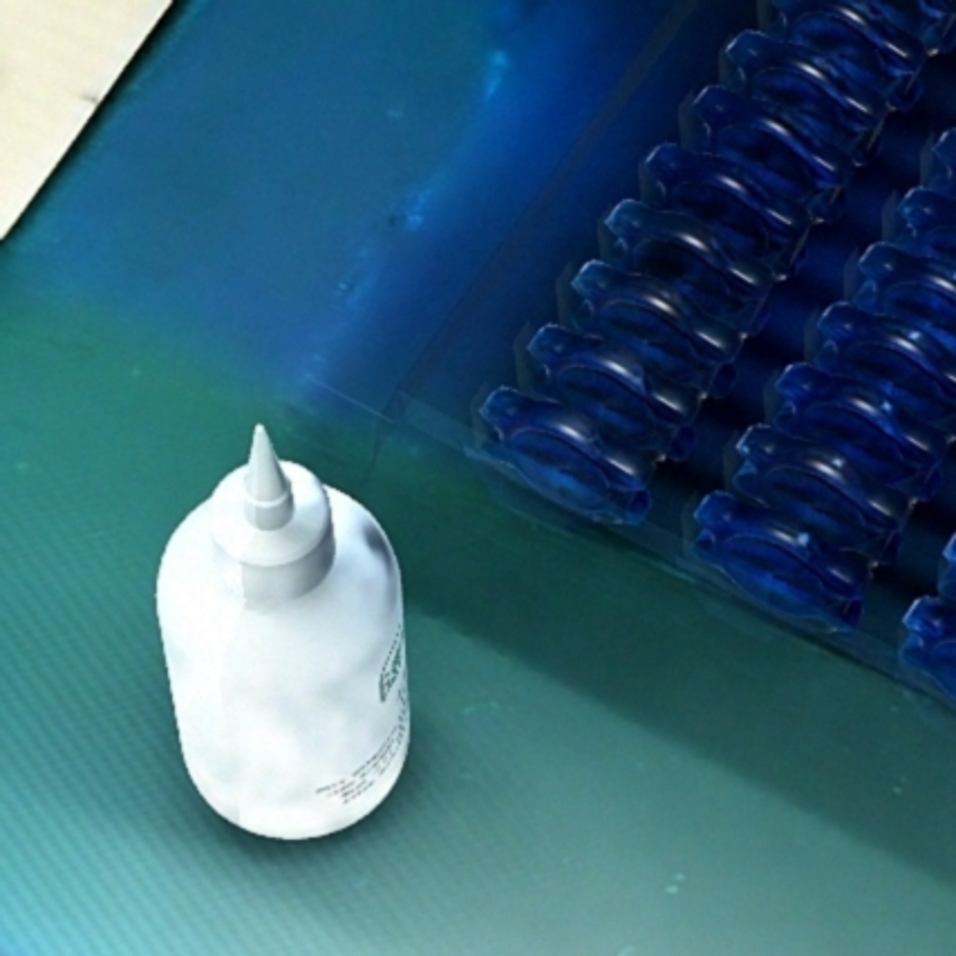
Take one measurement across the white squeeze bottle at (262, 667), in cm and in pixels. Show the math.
True size ≈ 5.2 cm
Endpoints: (170, 678), (405, 652)
Apparent size = √((405 − 170)² + (678 − 652)²) = 236 px
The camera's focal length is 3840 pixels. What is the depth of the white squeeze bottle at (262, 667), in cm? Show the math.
Distance from the camera = focal length × true size / apparent size = 3840 × 5.2 / 236 = 84.6 cm
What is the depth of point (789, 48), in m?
0.982
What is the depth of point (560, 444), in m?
0.922
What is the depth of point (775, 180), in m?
0.984
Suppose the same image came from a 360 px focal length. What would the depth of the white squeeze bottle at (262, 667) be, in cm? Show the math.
Distance from the camera = focal length × true size / apparent size = 360 × 5.2 / 236 = 7.9 cm
